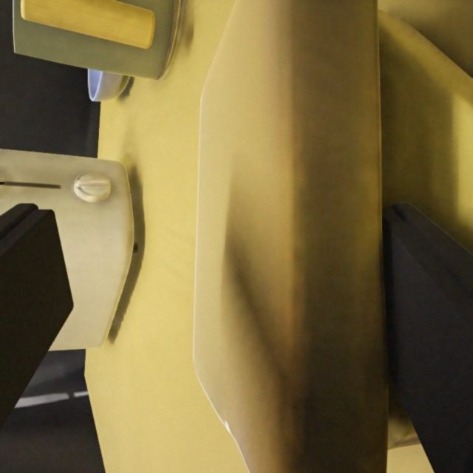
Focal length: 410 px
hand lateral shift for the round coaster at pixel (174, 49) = Left by 1.7 inches.
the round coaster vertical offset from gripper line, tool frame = Up by 1.2 inches.
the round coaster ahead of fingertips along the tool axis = 10.6 inches.
